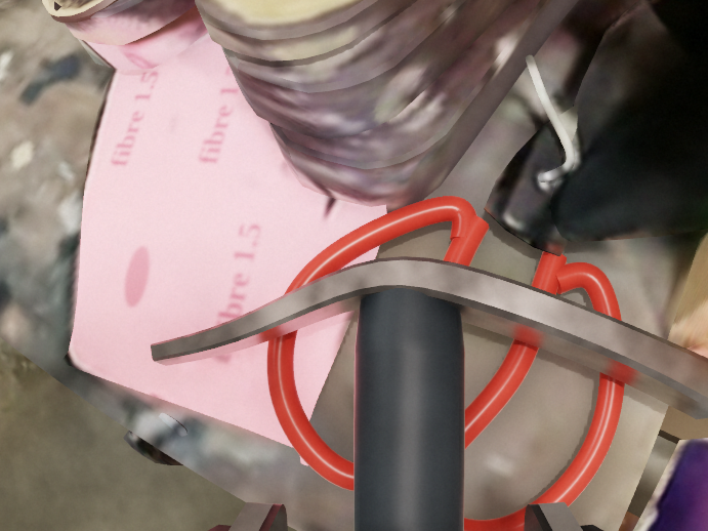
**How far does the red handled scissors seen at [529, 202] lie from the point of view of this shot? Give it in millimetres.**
approximately 207 millimeters

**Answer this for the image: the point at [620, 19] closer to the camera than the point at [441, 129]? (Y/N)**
N

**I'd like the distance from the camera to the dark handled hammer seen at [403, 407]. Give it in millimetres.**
approximately 167 millimeters

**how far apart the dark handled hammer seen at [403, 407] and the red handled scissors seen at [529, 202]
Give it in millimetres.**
approximately 84 millimeters

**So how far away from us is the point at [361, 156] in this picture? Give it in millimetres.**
approximately 186 millimeters

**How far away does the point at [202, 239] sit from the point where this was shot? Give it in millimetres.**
approximately 221 millimeters

